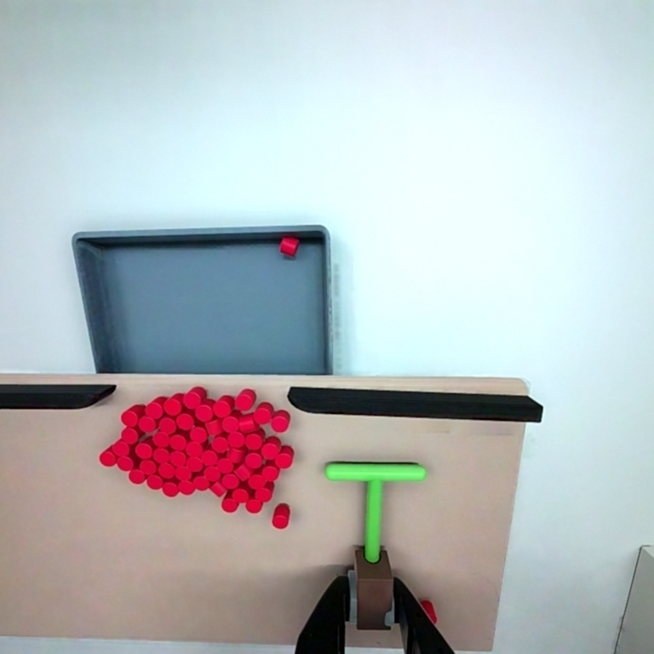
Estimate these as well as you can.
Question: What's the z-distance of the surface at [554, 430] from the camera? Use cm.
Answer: 11.7 cm

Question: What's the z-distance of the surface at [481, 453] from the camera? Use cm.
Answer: 10.1 cm

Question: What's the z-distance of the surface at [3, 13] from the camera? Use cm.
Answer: 9.4 cm

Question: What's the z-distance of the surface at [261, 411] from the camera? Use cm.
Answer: 9.3 cm

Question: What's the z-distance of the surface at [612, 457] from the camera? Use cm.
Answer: 11.8 cm

